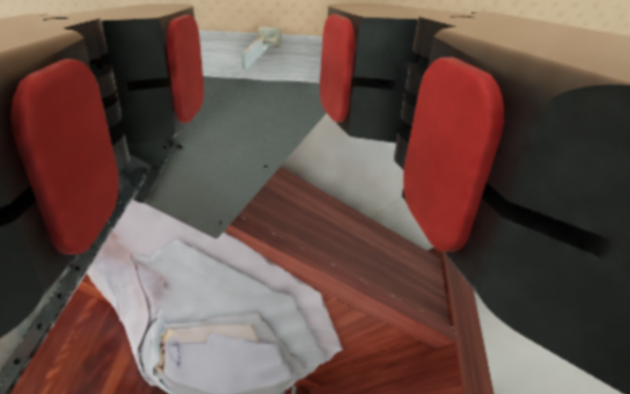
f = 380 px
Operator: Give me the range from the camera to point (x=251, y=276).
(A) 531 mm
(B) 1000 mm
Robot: B
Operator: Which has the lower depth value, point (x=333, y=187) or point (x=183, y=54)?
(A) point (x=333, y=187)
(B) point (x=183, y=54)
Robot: B
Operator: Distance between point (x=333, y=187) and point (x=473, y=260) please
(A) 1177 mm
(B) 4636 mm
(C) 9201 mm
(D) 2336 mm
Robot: A
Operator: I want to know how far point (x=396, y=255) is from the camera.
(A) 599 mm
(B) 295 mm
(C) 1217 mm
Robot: C
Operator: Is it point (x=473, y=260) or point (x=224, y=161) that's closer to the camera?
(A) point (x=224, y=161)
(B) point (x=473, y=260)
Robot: B
